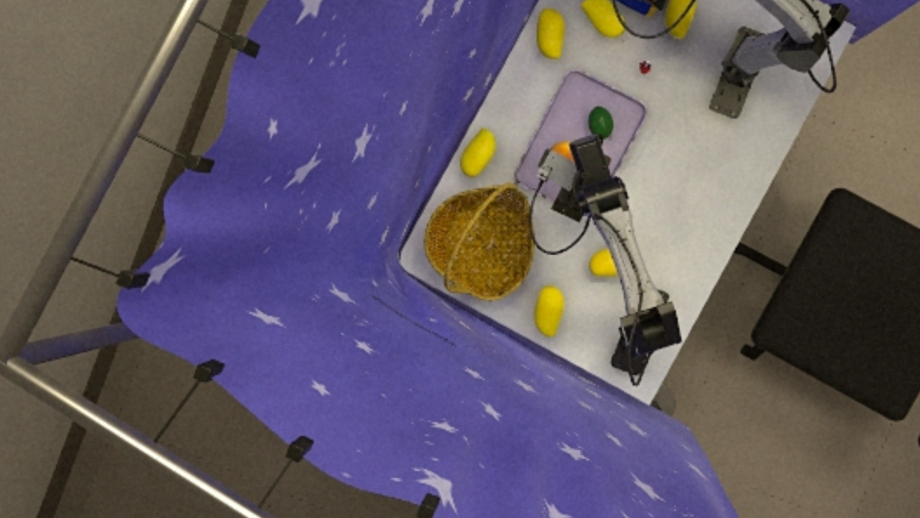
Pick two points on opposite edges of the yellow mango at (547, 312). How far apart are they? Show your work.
True span: about 11.2 cm
Endpoints: (542, 334), (554, 286)
Apparent span = sqrt((554 - 542)^2 + (334 - 286)^2) = 49 px
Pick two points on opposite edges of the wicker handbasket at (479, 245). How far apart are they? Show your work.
True span: about 24.8 cm
Endpoints: (471, 190), (487, 299)
Apparent span = sqrt((487 - 471)^2 + (299 - 190)^2) = 110 px
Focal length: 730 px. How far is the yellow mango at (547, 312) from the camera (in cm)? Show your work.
Distance from the camera = focal length * true span / apparent span = 730 * 11.2 / 49 = 166.9 cm
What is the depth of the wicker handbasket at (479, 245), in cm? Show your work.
Distance from the camera = focal length * true span / apparent span = 730 * 24.8 / 110 = 164.6 cm
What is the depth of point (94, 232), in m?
2.166
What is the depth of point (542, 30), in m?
1.636
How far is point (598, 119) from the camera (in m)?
1.619
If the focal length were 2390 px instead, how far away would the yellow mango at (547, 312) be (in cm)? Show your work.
Distance from the camera = focal length * true span / apparent span = 2390 * 11.2 / 49 = 546.3 cm
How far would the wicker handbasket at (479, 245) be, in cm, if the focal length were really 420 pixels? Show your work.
Distance from the camera = focal length * true span / apparent span = 420 * 24.8 / 110 = 94.7 cm
